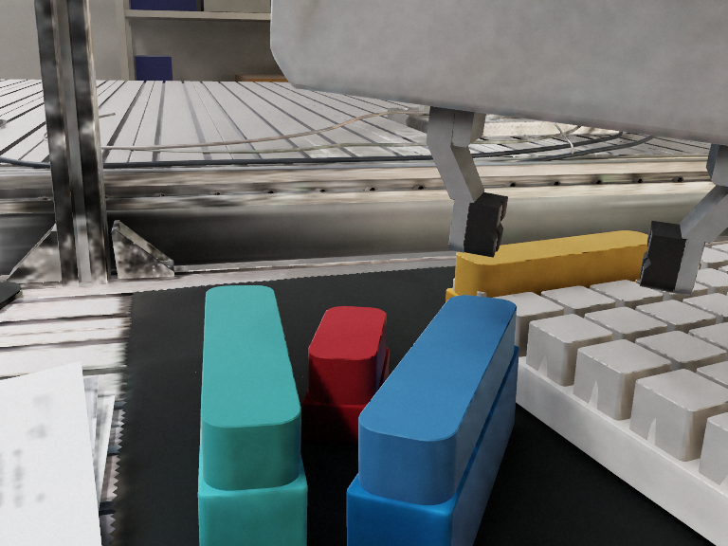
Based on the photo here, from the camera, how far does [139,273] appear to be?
508mm

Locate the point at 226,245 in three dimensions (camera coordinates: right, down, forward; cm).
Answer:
(-10.5, -2.1, 55.5)

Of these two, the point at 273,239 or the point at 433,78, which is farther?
the point at 273,239

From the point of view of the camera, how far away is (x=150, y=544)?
24.4cm

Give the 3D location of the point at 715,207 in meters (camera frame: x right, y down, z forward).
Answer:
(0.098, -0.018, 0.205)

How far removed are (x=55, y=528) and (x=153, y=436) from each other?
70 millimetres

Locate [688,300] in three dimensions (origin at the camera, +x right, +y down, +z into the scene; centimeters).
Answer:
(16.2, 1.4, 36.4)

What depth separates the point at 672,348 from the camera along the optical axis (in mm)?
304

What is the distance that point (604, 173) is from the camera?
0.619 meters

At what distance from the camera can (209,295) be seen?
0.307 meters

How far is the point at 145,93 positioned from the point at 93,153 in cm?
83.3

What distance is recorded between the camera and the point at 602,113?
0.200m

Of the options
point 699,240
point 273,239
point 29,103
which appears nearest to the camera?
point 699,240

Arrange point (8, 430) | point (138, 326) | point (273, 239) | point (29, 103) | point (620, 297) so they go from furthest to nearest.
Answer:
point (29, 103), point (273, 239), point (138, 326), point (620, 297), point (8, 430)

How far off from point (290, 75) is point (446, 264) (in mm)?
347

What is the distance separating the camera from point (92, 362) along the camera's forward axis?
0.381 m

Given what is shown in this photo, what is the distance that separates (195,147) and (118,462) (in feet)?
1.306

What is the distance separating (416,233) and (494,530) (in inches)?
14.12

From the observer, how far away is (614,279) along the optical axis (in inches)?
15.49

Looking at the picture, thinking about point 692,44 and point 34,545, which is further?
point 34,545

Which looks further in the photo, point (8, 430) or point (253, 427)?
point (8, 430)

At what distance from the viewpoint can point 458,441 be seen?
0.206 meters

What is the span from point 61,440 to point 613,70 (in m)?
0.243
